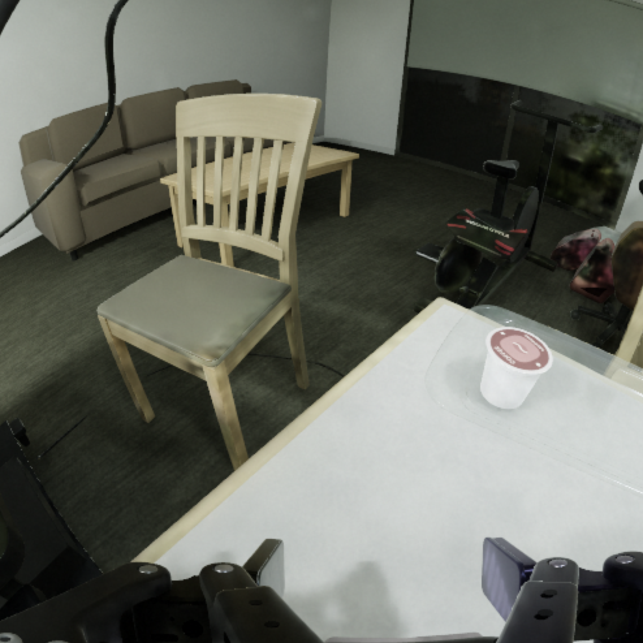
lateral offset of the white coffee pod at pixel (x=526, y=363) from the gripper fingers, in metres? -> Maybe 0.101 metres to the right.
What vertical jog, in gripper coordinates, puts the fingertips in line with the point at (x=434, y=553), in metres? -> It's 0.022 metres down.
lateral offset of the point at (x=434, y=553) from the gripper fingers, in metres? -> Maybe 0.031 metres to the right.
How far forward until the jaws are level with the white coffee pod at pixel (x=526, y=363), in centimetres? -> 10.9 centimetres from the fingertips.
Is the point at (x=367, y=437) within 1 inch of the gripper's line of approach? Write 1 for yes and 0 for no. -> 0
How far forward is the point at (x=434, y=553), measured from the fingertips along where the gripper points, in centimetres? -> About 7.4 centimetres.
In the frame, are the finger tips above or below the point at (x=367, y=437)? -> In the frame, the finger tips are below the point at (x=367, y=437).
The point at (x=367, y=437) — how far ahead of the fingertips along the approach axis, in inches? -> It's 4.9 inches.
